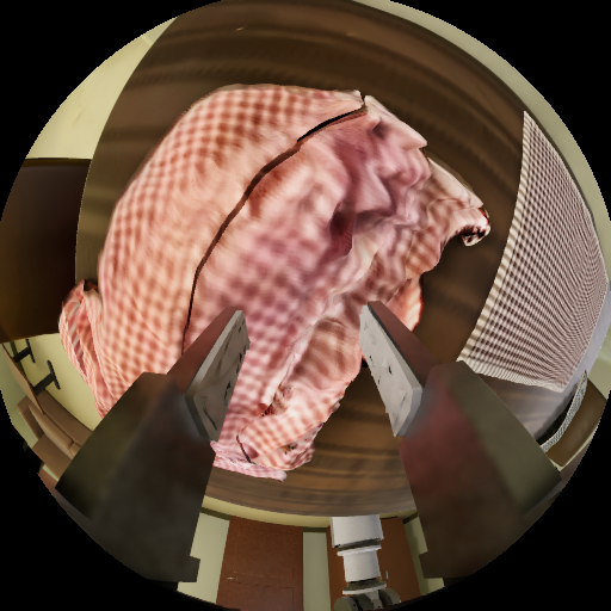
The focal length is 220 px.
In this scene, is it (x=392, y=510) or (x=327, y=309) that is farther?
(x=392, y=510)

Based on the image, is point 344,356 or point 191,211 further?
point 344,356

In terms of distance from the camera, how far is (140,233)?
91mm

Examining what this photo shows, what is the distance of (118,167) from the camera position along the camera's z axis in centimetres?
10.6

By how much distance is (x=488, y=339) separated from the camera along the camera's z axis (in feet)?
0.52

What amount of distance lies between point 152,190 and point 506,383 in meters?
0.40

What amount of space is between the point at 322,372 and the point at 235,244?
0.09 m

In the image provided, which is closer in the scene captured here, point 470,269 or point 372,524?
point 470,269

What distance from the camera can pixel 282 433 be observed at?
142 millimetres

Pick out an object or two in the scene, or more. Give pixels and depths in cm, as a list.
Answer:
- red checked towel [121,318]: 9.3 cm

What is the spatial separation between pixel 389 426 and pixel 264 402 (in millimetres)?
141

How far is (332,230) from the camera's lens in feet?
0.31

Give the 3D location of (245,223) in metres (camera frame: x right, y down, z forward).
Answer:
(-0.024, -0.033, 0.082)

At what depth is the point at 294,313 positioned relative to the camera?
0.11 meters

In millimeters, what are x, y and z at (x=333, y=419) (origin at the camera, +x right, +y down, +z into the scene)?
(26, 106, 184)

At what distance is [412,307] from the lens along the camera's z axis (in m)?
0.14

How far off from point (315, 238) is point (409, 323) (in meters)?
0.10

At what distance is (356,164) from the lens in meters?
0.09
